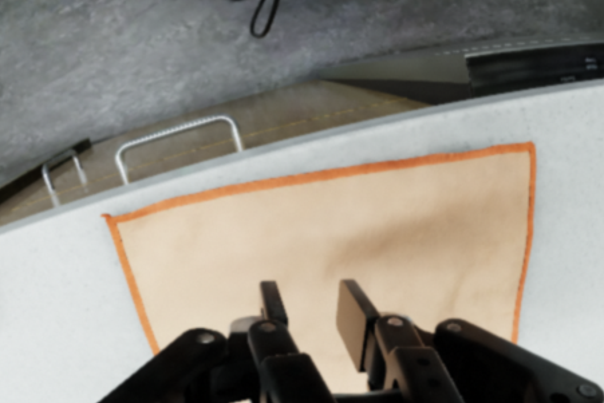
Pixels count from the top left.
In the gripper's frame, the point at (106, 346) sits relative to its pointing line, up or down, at 3.2 in down.
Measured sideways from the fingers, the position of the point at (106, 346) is 4.7 in left.
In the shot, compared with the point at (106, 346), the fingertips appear higher.
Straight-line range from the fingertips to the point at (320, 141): 4.2 in.
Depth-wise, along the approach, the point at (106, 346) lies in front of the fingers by 4.1 in.
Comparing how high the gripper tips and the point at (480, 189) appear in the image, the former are lower.
